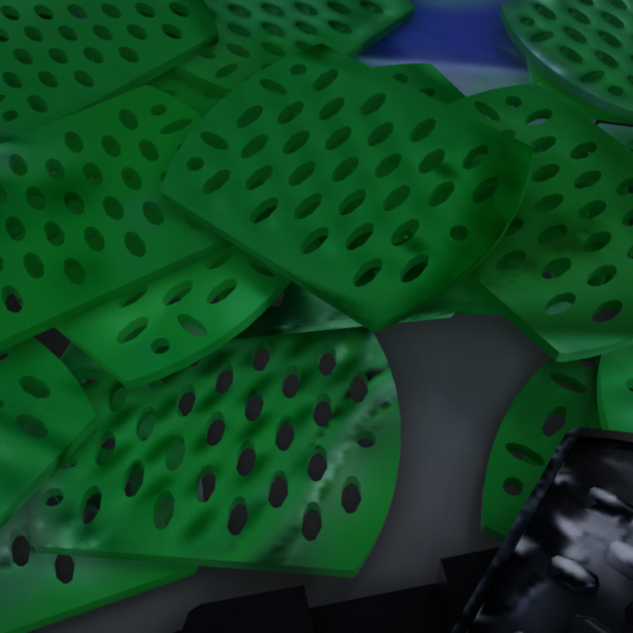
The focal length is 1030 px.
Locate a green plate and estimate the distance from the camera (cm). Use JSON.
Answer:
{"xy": [175, 250], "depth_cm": 23.6}

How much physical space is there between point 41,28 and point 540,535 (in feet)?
0.70

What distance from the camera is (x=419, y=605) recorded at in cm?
19.3

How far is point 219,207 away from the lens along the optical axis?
23.8 cm

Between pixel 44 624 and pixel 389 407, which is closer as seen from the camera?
pixel 44 624

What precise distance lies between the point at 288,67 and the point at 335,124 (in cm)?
2.4

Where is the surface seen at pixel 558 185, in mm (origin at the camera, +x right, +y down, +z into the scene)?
(58, -31, 245)

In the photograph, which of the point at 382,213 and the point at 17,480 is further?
the point at 382,213

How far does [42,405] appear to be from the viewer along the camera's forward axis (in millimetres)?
220

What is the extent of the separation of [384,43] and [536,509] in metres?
0.18

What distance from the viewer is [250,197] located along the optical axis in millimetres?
239

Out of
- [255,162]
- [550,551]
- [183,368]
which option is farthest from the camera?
[255,162]

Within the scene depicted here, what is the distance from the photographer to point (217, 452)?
217mm

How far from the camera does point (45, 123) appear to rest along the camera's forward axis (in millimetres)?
276

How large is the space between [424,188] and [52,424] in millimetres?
98

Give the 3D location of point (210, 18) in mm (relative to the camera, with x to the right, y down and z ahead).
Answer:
(-31, -87, 300)

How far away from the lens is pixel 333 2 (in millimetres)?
318

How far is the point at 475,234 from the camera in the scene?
22.7cm
